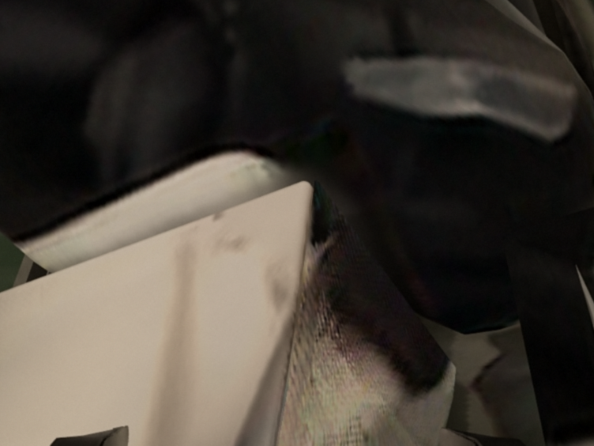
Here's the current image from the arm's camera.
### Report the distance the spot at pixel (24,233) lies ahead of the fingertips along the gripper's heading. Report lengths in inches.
About 14.7 in.

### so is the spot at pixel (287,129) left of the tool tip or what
No.

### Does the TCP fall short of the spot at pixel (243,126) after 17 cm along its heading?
Yes.

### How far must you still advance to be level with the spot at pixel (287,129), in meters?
About 0.314 m.

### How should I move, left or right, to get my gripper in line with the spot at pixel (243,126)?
Left.

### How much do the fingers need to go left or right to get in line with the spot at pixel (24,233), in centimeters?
Left: 18.6 cm.

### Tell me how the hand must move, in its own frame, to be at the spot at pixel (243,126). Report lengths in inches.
Left: 0.7 in, up: 4.7 in and forward: 13.6 in.

